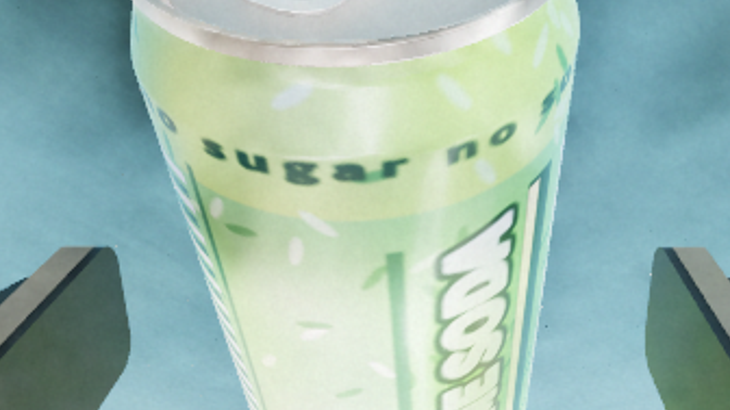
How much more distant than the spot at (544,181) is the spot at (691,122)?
Subtracting the depth of the spot at (544,181) from that of the spot at (691,122) gives 4.6 centimetres.
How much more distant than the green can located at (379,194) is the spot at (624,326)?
Subtracting the depth of the green can located at (379,194) from that of the spot at (624,326) gives 10.8 centimetres.
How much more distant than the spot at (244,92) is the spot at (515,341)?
Subtracting the depth of the spot at (244,92) from that of the spot at (515,341) gives 4.1 centimetres.
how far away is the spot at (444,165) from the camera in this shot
The distance from the camera to the spot at (444,165) is 8.5 centimetres.
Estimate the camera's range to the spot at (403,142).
The camera sees the spot at (403,142) at a depth of 8.2 centimetres.
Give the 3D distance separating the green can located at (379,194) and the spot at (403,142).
From the green can located at (379,194) to the spot at (403,142) it is 0.7 centimetres.
